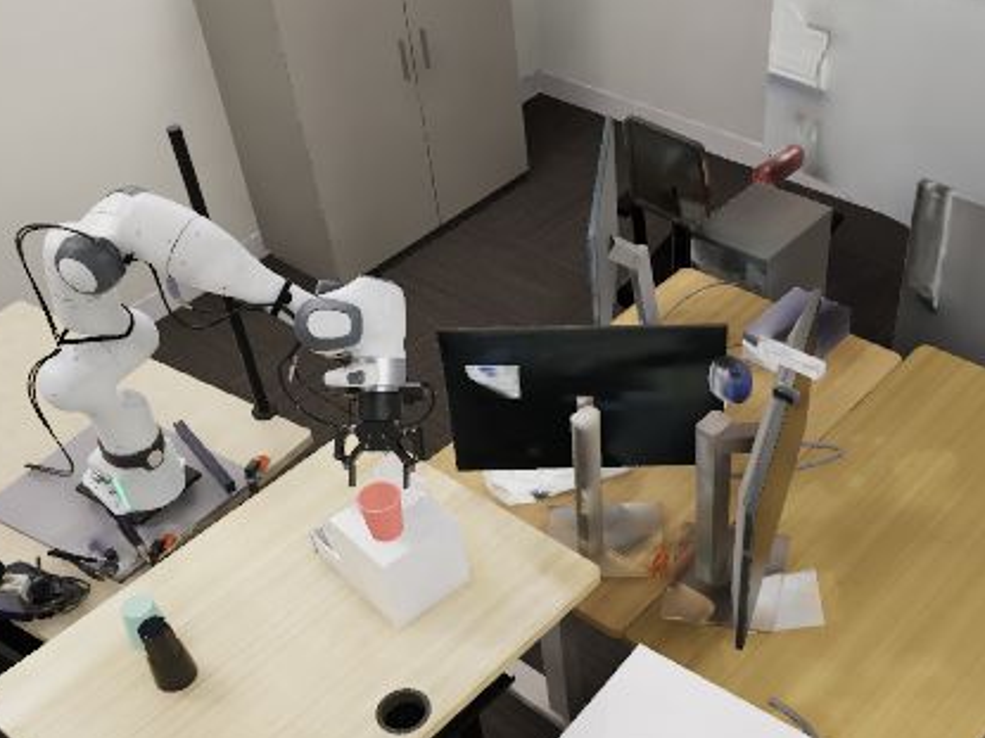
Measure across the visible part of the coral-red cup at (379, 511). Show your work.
True size: about 10.5 cm
Edge pixels: (377, 481), (383, 543)
Apparent size = sqrt((383 - 377)^2 + (543 - 481)^2) = 62 px
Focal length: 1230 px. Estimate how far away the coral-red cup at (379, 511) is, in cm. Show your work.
Distance from the camera = focal length * true size / apparent size = 1230 * 10.5 / 62 = 208.3 cm
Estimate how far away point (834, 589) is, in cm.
240.4
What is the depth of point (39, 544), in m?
2.53
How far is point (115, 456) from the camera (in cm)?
242.0
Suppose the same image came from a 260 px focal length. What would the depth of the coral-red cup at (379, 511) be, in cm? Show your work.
Distance from the camera = focal length * true size / apparent size = 260 * 10.5 / 62 = 44.0 cm
